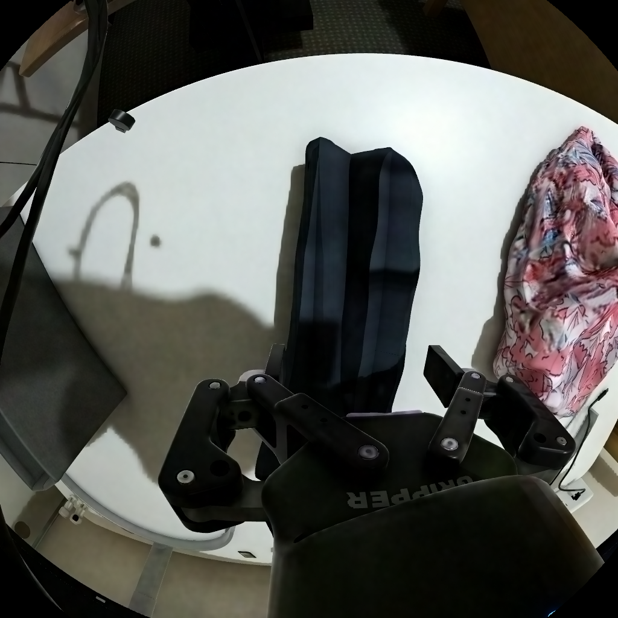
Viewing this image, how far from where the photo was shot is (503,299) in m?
0.195

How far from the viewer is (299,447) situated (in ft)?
0.307

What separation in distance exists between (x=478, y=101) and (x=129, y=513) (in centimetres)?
77.9

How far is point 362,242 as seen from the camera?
144 millimetres

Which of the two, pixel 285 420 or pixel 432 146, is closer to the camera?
pixel 285 420

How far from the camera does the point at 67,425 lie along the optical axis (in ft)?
0.481

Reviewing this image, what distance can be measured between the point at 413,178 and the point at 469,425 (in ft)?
0.426

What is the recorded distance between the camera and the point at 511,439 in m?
0.086

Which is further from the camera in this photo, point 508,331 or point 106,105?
point 106,105

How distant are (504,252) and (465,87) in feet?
0.480

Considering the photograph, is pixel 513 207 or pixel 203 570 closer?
pixel 513 207

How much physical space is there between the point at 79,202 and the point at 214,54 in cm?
111.5

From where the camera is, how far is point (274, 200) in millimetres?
178

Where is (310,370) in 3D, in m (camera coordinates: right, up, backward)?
(0.001, -0.041, -0.174)

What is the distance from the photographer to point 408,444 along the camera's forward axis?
7.5 centimetres

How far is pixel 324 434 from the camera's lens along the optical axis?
73 mm

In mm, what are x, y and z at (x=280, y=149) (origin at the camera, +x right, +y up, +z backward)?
(-20, 113, -167)

